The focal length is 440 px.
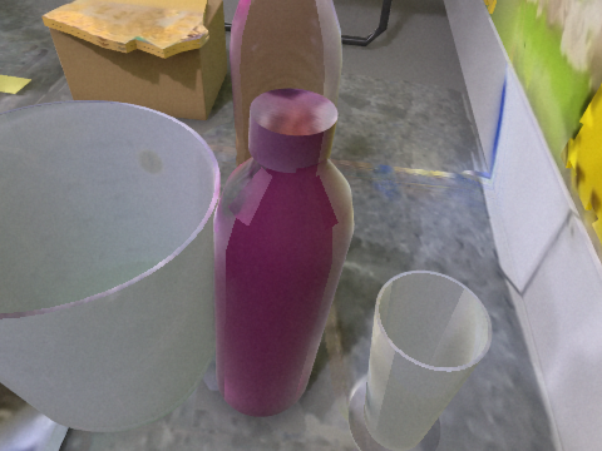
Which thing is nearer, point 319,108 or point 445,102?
point 319,108

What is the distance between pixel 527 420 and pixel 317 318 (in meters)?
0.166

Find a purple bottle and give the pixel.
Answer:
[304,228]

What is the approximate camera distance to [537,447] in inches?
9.90

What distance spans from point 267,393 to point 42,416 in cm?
12.7

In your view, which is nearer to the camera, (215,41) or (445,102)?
(215,41)

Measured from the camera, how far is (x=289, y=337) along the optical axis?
192 millimetres

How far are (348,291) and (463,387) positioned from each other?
99 millimetres

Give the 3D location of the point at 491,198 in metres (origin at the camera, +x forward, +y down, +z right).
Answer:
(0.406, -0.025, 0.178)

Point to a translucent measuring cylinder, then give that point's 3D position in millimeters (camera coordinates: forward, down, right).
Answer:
(438, 312), at (205, 41, 65)

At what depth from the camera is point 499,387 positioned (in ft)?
0.906

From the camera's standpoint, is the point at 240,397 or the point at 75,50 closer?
the point at 240,397

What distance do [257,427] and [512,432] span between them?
0.150m

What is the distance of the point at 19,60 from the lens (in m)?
0.528

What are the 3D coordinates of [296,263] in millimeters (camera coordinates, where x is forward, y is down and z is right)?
(158, 14, -1)

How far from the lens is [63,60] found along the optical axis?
430 mm

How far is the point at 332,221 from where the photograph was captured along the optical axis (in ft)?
0.513

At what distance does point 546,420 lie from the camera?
26.3 centimetres

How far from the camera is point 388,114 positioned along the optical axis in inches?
19.60
